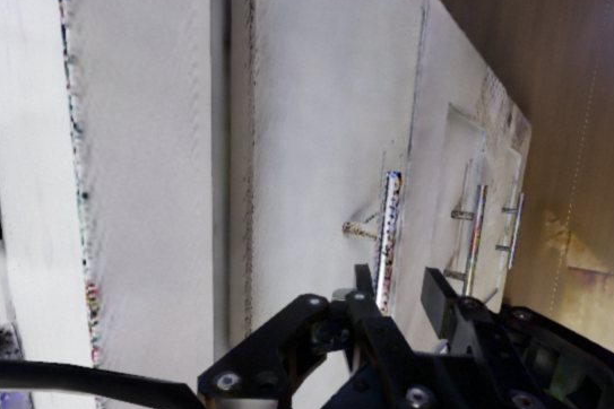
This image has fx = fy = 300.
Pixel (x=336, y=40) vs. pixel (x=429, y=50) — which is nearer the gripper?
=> pixel (x=336, y=40)
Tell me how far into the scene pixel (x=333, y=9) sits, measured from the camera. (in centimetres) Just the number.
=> 15.7
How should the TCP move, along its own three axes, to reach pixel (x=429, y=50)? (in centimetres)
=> right by 4.1, then up by 14.9, then forward by 12.2
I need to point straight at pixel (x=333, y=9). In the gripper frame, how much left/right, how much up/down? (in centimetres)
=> left by 3.4, then up by 14.2
